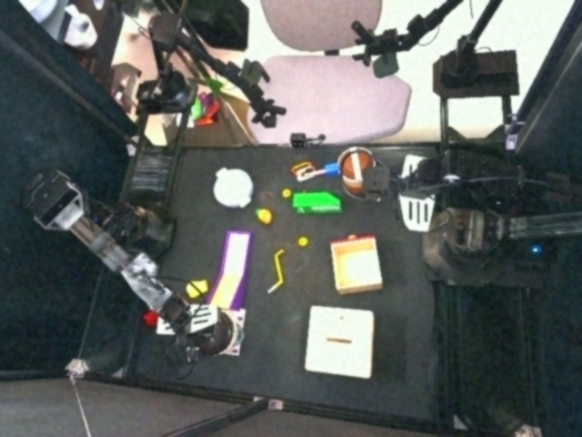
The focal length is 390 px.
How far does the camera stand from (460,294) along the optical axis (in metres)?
0.99

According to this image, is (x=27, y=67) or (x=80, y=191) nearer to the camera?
(x=80, y=191)

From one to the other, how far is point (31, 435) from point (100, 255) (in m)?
0.35

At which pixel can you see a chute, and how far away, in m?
(303, 201), 1.110 m

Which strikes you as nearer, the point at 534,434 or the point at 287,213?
the point at 534,434

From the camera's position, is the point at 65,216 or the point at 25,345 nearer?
the point at 65,216

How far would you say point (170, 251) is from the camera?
122.7cm

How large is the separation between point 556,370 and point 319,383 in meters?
0.52

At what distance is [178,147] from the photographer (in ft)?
4.36

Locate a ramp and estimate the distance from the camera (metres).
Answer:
[222,298], 1.086 metres

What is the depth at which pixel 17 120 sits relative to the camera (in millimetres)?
969

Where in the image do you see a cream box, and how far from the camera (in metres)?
(328, 329), 0.932 metres

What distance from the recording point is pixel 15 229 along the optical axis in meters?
1.04

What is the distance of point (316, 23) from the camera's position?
153.1cm

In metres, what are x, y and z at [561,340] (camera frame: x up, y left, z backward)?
(-0.231, -0.512, -0.739)

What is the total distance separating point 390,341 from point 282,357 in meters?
0.29

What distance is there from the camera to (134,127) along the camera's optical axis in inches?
56.57

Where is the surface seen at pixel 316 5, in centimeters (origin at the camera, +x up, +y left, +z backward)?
(79.7, -9.7, -146.1)

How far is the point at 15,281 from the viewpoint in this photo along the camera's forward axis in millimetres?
972

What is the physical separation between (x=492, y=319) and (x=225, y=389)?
2.319 ft
